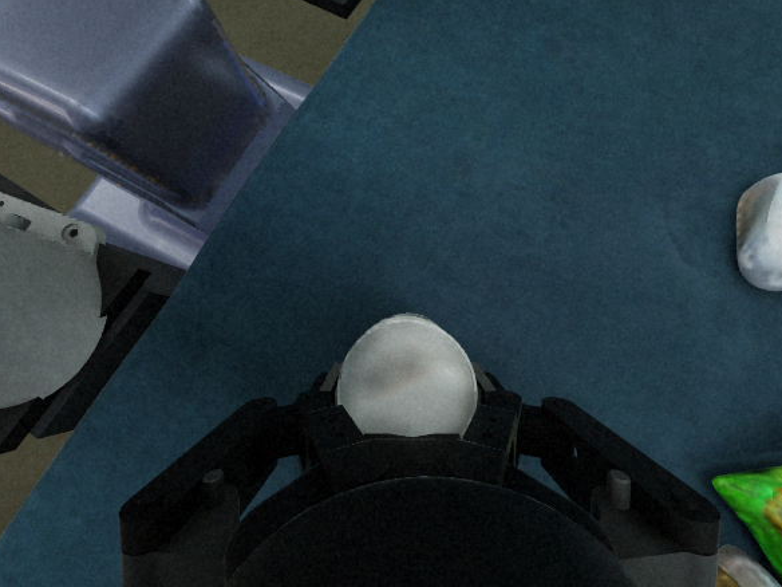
gripper advance to level with point (552,240) - 0.124 m
gripper advance to level with point (761,349) - 0.092 m
shift to point the jaws at point (552,240) - right by 0.135 m; up by 0.077 m
L/R of point (761,349) w.r.t. gripper - right
